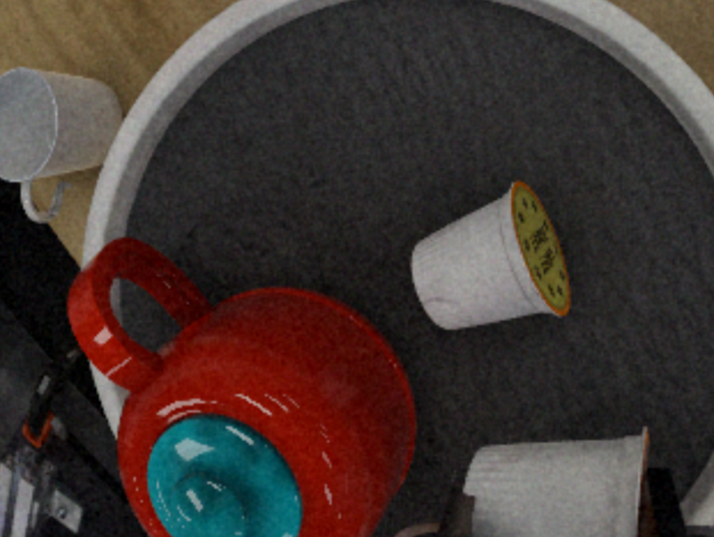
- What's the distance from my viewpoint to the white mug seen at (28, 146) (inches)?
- about 19.3 in
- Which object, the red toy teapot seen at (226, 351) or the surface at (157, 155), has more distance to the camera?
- the surface at (157, 155)
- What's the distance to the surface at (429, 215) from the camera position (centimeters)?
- about 28.2 cm
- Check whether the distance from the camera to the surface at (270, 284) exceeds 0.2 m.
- yes
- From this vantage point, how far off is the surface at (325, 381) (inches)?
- about 9.2 in
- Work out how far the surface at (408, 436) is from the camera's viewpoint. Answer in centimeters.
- about 28.0 cm
